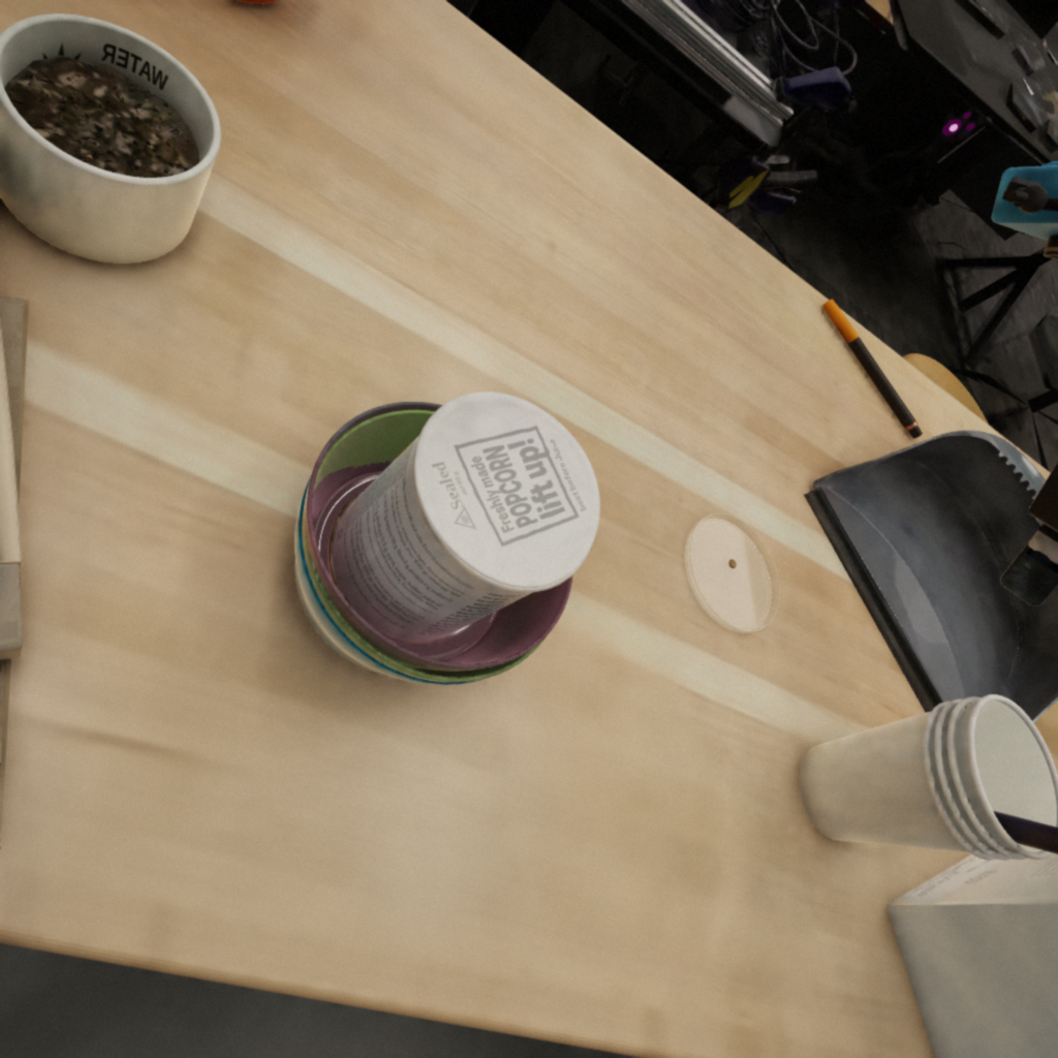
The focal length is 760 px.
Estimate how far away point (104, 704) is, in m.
0.28
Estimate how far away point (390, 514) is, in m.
0.27
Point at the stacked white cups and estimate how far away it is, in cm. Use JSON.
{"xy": [946, 783], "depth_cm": 37.3}
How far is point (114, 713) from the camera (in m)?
0.28
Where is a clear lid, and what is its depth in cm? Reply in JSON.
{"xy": [747, 607], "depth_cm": 48.4}
